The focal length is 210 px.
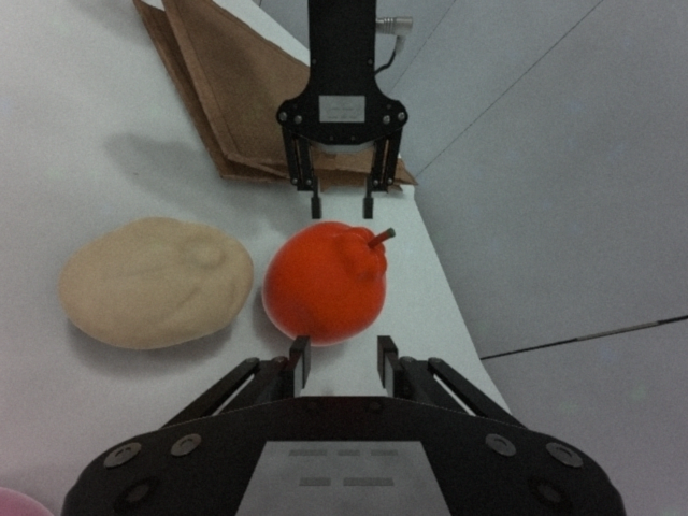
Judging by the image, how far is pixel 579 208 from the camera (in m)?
0.25

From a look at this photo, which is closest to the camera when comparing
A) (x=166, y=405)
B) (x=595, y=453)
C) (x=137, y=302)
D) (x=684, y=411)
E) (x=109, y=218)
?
(x=137, y=302)

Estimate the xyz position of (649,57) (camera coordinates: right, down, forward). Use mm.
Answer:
(351, -230, 242)

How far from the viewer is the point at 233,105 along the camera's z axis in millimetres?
189

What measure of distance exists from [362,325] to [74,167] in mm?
186

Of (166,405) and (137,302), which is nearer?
(137,302)

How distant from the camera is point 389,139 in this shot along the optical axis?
16.3 cm

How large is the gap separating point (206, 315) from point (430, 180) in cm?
49.4

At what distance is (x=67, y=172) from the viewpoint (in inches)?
4.59

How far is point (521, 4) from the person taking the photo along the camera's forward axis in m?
0.40

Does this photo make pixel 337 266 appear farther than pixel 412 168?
No

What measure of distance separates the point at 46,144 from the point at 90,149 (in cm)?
1.6

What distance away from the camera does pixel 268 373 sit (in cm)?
7.1

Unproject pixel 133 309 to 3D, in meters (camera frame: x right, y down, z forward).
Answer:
(-0.072, 0.017, 0.072)

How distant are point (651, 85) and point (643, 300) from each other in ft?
0.79

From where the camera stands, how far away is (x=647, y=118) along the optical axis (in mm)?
230

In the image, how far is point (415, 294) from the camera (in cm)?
26.1
